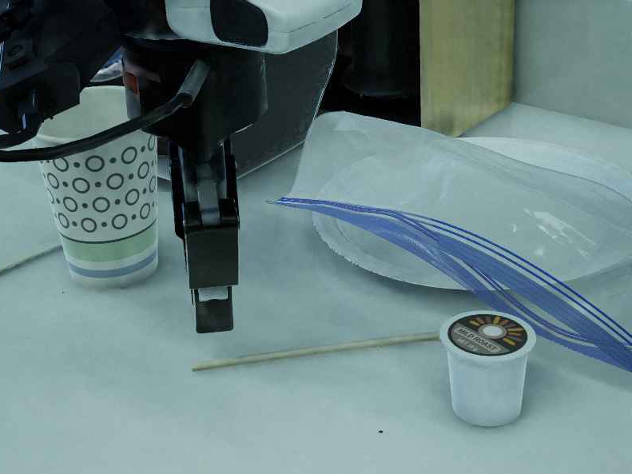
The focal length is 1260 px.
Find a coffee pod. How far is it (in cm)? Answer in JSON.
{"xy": [481, 368], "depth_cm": 65.2}
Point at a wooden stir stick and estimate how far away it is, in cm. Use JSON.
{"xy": [424, 337], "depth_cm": 74.9}
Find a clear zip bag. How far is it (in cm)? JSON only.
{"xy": [498, 208], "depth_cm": 70.3}
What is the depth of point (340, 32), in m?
1.14
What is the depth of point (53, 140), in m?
0.78
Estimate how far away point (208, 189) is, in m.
0.64
